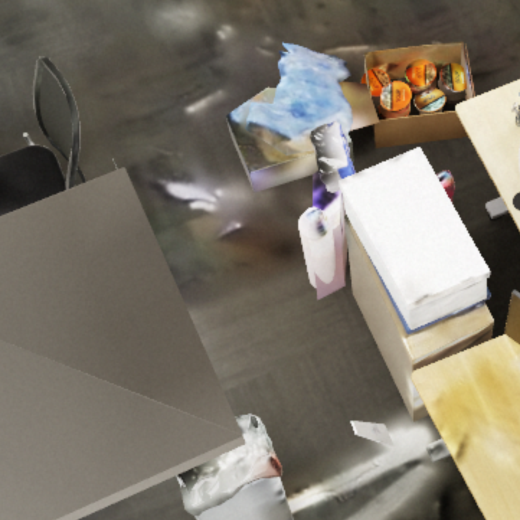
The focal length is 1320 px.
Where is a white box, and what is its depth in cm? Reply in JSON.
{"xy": [409, 235], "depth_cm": 425.7}
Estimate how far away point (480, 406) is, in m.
4.290
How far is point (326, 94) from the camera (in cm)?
535.6
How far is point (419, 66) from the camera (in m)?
5.491
